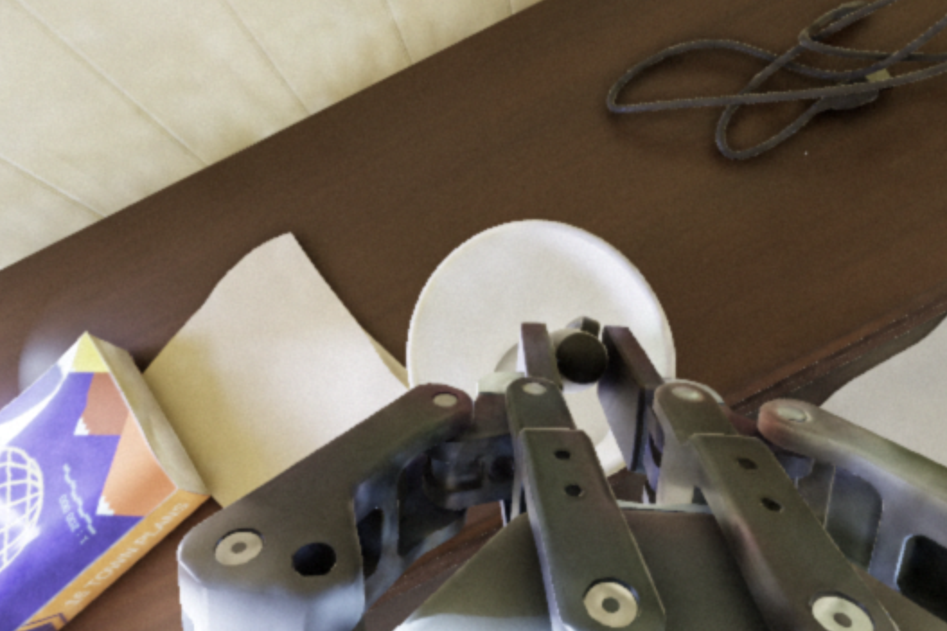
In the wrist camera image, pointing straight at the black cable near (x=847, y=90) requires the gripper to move up.
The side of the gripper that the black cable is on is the right.
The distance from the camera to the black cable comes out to 0.300 m.
